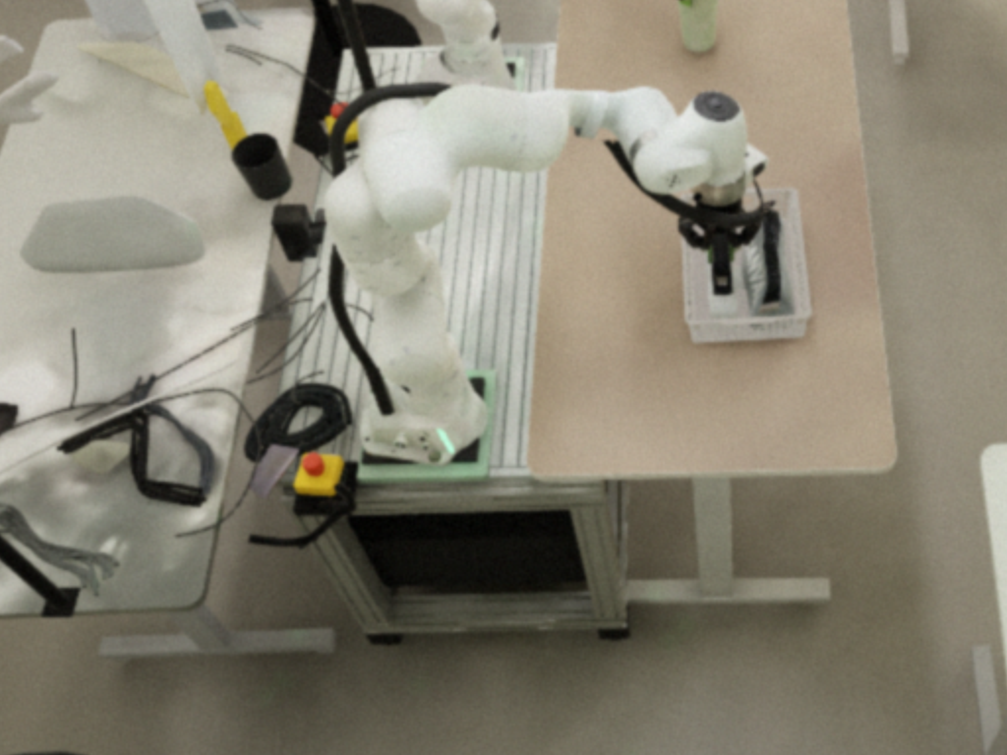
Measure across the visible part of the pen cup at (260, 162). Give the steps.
Physical size ≈ 13.1 cm
Opposite edges: (247, 135), (278, 198)
Apparent size = √((278 - 247)² + (198 - 135)²) = 70 px
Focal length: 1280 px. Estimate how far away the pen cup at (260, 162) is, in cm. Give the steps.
Distance from the camera = focal length × physical size / apparent size = 1280 × 13.1 / 70 = 239.5 cm
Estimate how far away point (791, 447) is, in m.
2.099
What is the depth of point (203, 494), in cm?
215.0
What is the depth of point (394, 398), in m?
2.209
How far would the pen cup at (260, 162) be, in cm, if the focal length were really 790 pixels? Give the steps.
Distance from the camera = focal length × physical size / apparent size = 790 × 13.1 / 70 = 147.8 cm
